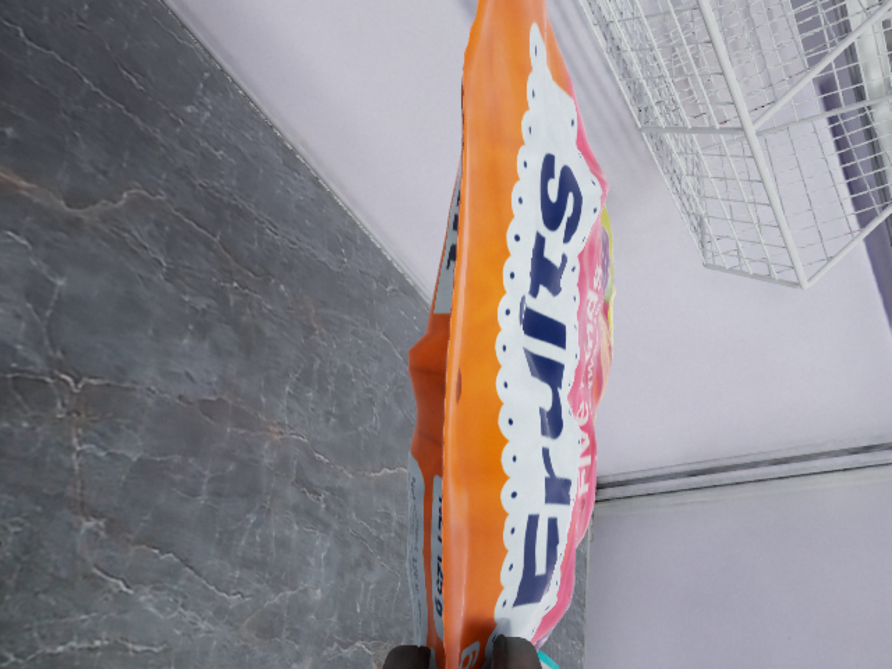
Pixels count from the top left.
To face the long white wire basket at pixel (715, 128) head-on, the hand should translate 117 mm right and 47 mm up.
The long white wire basket lies ahead of the gripper tips, along the gripper axis, by 247 mm.
